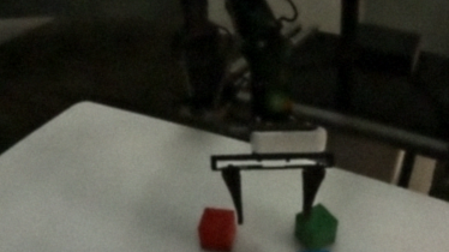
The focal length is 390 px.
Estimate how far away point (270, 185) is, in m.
0.740
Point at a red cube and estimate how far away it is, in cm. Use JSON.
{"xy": [221, 227], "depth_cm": 60.0}
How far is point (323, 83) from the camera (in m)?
0.987
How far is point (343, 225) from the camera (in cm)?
64.1
